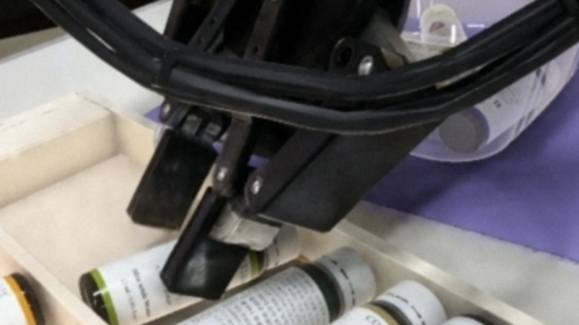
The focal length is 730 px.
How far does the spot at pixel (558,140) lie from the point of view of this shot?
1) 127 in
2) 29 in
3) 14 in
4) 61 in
3
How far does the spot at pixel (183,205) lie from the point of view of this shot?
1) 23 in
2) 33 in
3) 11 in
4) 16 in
3
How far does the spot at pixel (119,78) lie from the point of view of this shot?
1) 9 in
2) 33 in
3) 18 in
3
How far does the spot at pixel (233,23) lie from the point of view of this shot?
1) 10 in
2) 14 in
1
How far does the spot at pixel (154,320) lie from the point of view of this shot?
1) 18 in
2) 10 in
2
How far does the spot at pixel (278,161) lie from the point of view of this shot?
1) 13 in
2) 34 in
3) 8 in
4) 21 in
3
